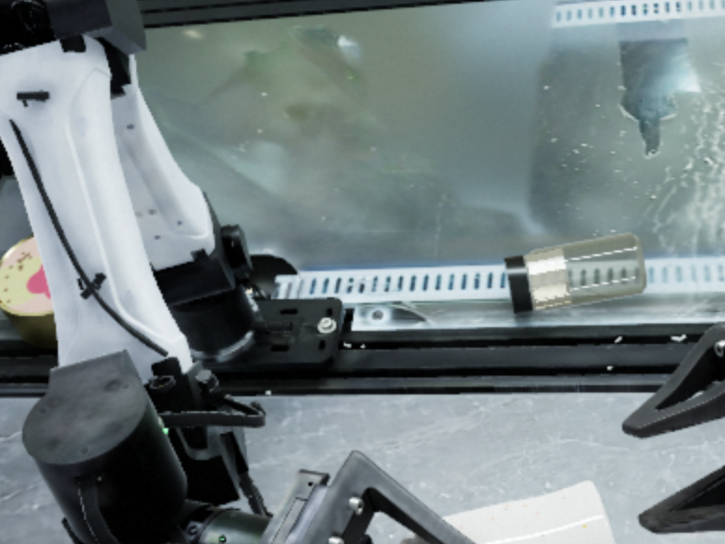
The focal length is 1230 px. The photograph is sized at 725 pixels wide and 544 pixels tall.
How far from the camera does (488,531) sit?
511 millimetres

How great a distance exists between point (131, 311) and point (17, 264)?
49.8 centimetres

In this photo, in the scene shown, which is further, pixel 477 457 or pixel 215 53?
pixel 215 53

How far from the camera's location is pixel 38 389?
105.1cm

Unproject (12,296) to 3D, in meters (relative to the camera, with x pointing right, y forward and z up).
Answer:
(-0.300, 1.066, -0.021)

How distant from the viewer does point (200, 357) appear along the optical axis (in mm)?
996

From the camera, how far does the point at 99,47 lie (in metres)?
0.655

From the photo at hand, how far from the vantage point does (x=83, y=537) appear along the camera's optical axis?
559 millimetres

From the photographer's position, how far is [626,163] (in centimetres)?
109.4

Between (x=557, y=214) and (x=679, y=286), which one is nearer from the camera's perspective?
(x=679, y=286)

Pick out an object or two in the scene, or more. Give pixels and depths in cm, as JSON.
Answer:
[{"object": "clear jar", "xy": [613, 266], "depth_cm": 95.1}]

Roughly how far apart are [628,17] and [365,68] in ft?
0.893

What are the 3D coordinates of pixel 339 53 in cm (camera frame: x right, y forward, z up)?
(-2.4, 130.3, 23.0)

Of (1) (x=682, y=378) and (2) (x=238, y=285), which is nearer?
(1) (x=682, y=378)

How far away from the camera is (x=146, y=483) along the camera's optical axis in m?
0.543

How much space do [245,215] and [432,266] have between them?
0.199m

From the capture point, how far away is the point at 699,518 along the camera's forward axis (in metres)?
0.519

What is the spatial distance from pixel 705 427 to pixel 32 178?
51.6 cm
